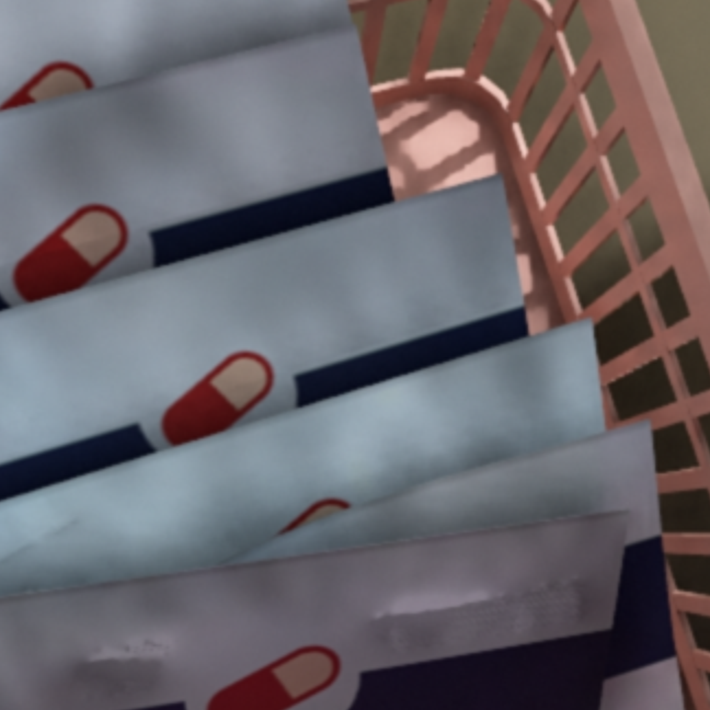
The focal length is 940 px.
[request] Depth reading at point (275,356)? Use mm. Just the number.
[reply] 124
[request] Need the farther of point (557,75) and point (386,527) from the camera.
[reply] point (557,75)
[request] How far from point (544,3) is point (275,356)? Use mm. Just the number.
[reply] 71
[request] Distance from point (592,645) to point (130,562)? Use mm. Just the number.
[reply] 59
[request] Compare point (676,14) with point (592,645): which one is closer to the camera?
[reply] point (592,645)
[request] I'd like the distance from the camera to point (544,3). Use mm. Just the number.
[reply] 145
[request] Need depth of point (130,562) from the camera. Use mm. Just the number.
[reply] 117
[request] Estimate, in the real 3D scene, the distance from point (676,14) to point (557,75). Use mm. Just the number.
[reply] 28
